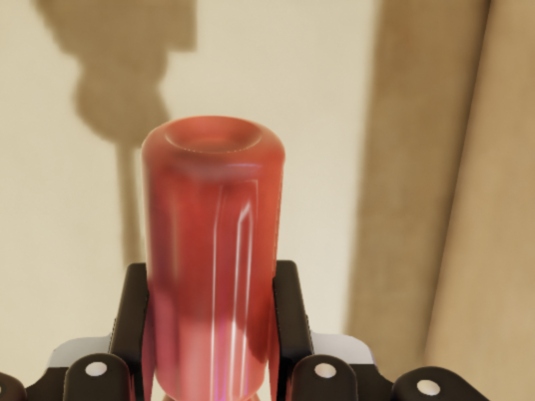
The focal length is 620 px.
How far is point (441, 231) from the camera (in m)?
0.236
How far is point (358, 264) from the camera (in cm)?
24.2
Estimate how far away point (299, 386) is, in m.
0.112
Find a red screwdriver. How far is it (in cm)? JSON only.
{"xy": [205, 224], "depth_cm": 12.2}
